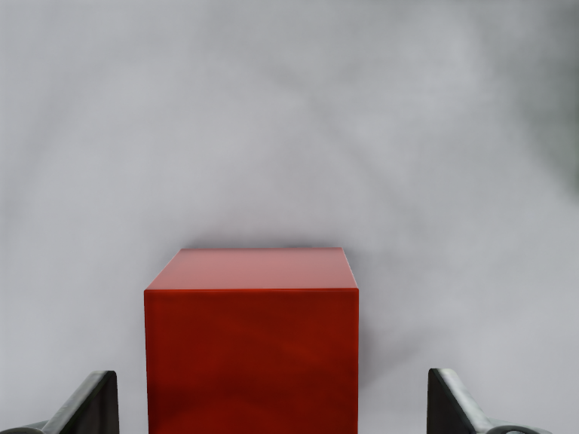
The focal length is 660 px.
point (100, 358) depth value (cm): 21.1
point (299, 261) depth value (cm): 18.4
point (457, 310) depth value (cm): 20.8
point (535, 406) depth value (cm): 21.2
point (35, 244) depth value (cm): 20.6
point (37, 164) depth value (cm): 20.3
